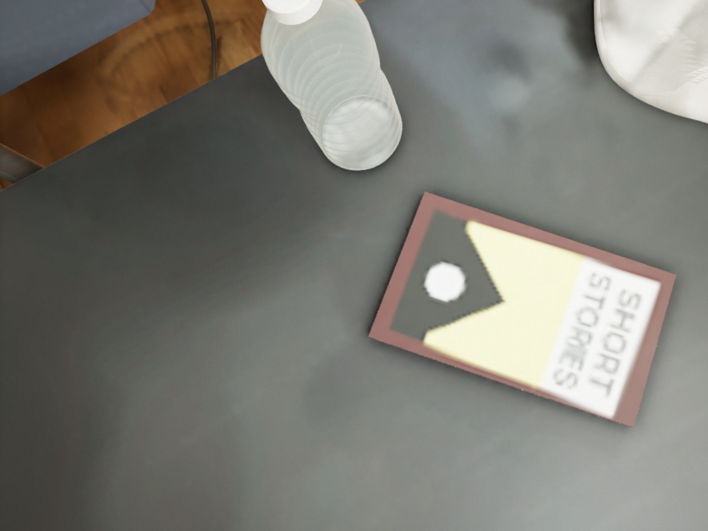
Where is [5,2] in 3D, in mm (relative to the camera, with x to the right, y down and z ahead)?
(-91, -69, 198)

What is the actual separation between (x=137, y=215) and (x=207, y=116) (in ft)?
0.309

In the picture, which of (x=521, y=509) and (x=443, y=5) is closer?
(x=521, y=509)

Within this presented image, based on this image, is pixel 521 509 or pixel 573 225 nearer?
pixel 521 509

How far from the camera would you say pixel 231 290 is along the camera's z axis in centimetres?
55.7

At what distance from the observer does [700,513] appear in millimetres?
466

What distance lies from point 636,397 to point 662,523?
0.078 m

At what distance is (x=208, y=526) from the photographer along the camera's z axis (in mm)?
524

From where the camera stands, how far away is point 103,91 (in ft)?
3.777

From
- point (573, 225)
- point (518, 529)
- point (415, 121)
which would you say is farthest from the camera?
point (415, 121)

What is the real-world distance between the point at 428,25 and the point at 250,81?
0.144 meters

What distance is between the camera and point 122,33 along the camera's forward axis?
1.166 meters

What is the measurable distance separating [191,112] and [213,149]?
38 millimetres

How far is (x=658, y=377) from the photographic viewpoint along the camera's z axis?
0.487m

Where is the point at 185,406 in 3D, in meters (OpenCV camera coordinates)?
(-0.122, 0.102, 0.545)

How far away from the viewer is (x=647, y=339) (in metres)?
0.480

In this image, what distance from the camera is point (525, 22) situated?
0.556m
